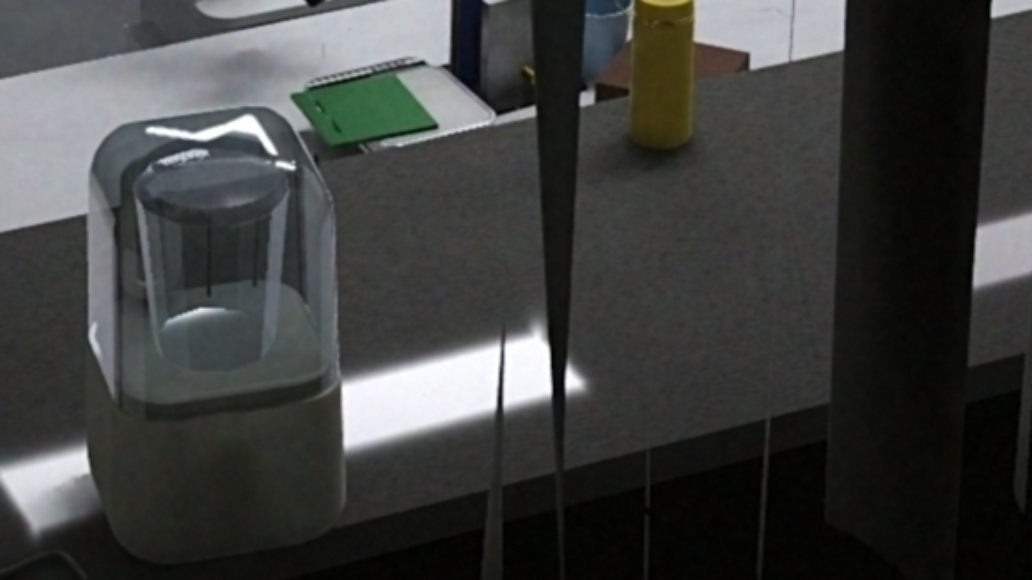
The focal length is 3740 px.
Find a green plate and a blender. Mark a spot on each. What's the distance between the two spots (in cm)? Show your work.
Green plate: at (382, 100), depth ≈ 393.6 cm
Blender: at (201, 332), depth ≈ 299.7 cm
Offset across the image ≈ 20.4 cm
Depth offset = 393.6 − 299.7 = 93.9 cm
Distance = √(offset across the image² + depth offset²) = √(20.4² + 93.9²) = 96.1 cm
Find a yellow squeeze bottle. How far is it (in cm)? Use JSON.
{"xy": [674, 71], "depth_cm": 369.7}
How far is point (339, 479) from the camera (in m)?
3.110
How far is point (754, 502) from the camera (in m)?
3.368
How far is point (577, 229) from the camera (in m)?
3.598
